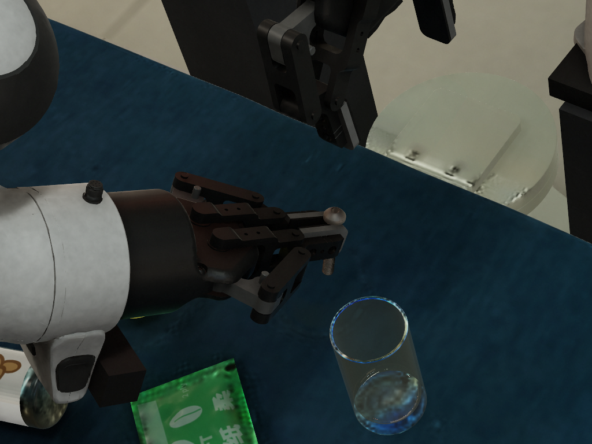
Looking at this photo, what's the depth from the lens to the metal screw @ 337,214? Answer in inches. Looks like 34.2 inches.
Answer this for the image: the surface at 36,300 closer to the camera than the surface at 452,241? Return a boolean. true
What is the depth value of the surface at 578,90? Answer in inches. The surface at 578,90 sits about 44.3 inches away.
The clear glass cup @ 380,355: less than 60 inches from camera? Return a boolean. true
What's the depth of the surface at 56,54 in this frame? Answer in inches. It's about 27.2 inches away.
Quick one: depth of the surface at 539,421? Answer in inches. The camera is 38.0 inches from the surface at 539,421.
